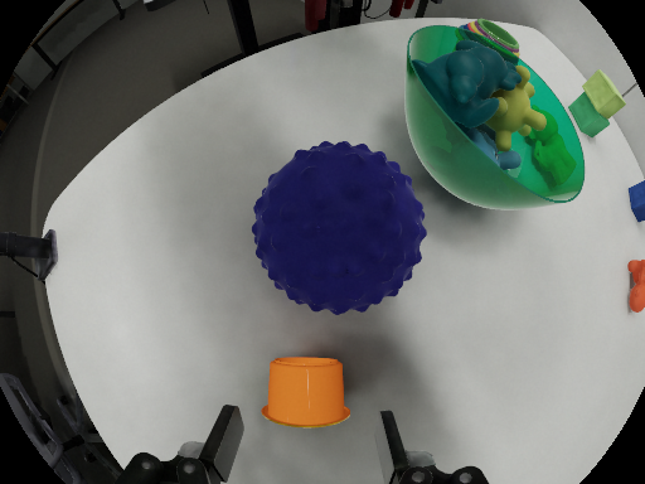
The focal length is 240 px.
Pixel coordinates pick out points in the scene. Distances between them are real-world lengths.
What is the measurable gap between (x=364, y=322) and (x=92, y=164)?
1.082 feet

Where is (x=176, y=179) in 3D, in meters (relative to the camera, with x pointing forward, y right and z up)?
(0.176, -0.123, 0.053)

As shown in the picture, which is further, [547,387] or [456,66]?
[547,387]

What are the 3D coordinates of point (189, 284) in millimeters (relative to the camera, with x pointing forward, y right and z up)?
(158, -97, -31)

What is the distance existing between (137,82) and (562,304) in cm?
198.7

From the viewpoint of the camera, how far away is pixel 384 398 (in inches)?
5.60

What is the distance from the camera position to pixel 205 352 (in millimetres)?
148

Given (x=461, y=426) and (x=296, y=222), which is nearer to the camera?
(x=296, y=222)

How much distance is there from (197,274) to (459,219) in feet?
0.666

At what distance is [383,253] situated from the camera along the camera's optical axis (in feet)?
0.271

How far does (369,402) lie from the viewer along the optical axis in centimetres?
14.2

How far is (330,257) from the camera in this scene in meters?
0.084

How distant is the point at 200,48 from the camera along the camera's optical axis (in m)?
1.047

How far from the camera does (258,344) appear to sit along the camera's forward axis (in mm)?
150

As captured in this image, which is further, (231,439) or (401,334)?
(401,334)

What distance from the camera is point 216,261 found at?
0.162 meters

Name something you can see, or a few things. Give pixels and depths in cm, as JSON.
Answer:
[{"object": "orange small stacking cup", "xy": [299, 392], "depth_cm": 10.4}, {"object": "small green container", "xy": [508, 40], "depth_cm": 15.1}, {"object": "purple ball", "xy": [362, 232], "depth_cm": 8.2}]

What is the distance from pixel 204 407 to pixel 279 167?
0.194 metres
